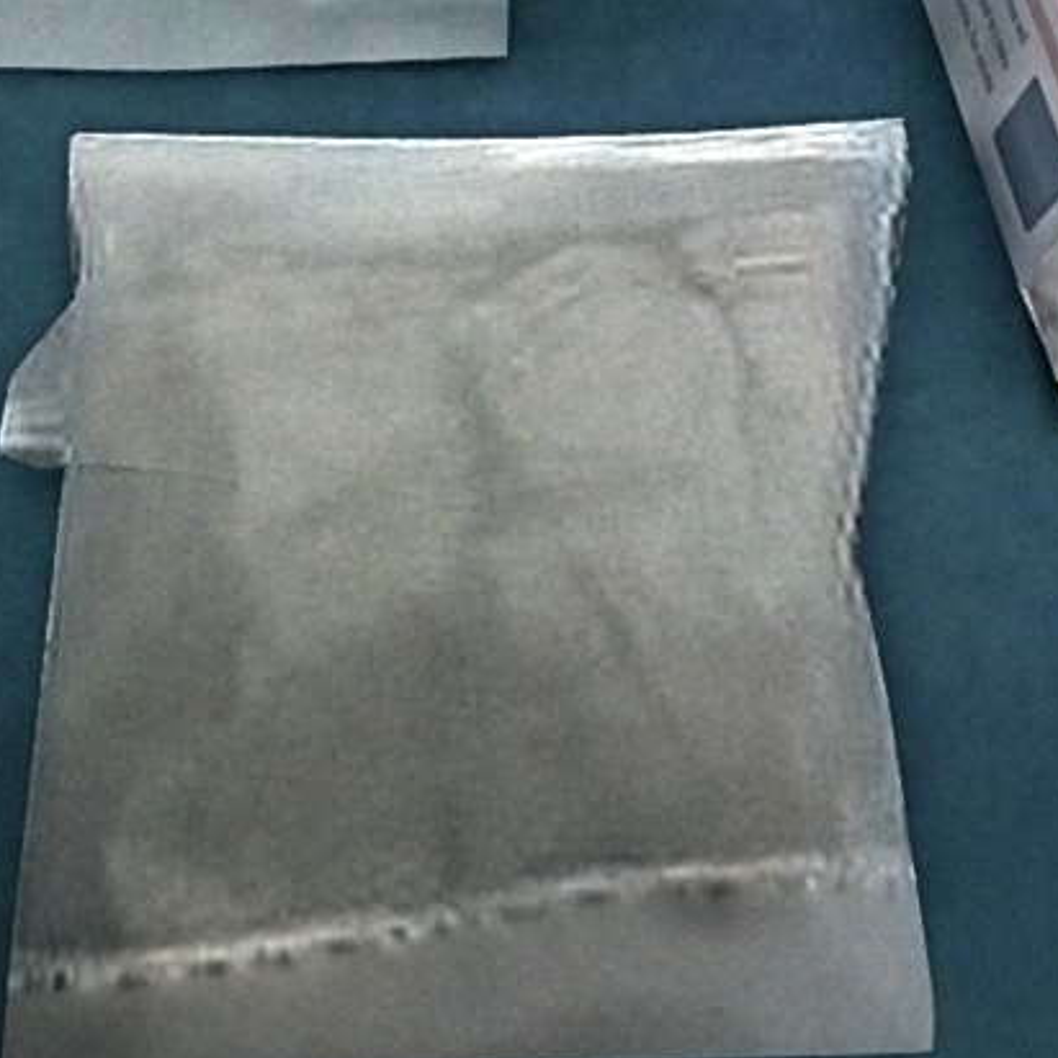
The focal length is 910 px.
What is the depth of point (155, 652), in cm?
18.6
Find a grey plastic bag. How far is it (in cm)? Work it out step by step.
Position in the image: (583, 567)
Opposite edges: (49, 607), (864, 591)
Size in the image = √((864 − 49)² + (607 − 591)²) = 815 px
Real size ≈ 17.4 cm
Depth = focal length × real size / size in the image = 910 × 17.4 / 815 = 19.4 cm
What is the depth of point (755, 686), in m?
0.183
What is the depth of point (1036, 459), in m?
0.213
